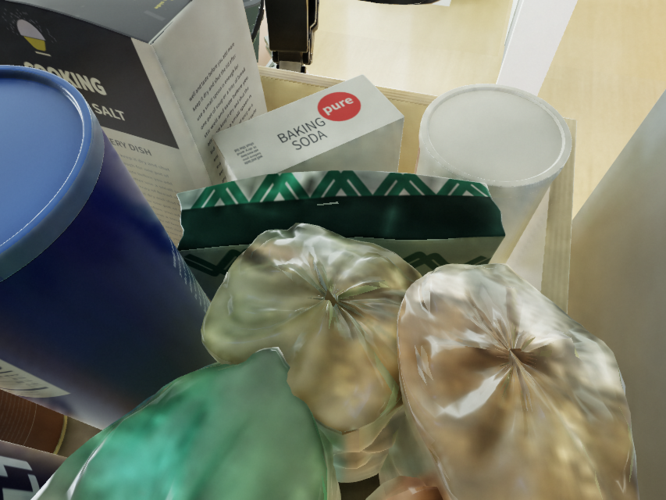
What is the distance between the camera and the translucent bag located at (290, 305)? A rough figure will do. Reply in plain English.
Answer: The distance from the camera to the translucent bag located at (290, 305) is 0.13 metres.
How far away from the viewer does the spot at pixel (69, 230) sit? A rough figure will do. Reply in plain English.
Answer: The spot at pixel (69, 230) has a depth from the camera of 0.10 metres.
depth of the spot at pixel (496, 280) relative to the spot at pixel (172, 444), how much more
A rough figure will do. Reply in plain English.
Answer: The camera's distance to the spot at pixel (496, 280) is greater than its distance to the spot at pixel (172, 444) by 0.05 metres.
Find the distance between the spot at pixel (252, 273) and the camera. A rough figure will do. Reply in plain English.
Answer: By my estimate, the spot at pixel (252, 273) is 0.14 metres from the camera.
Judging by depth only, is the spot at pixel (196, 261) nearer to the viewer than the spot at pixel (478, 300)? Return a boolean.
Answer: False
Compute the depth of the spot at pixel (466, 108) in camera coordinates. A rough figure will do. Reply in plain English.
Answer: In camera coordinates, the spot at pixel (466, 108) has a depth of 0.23 metres.
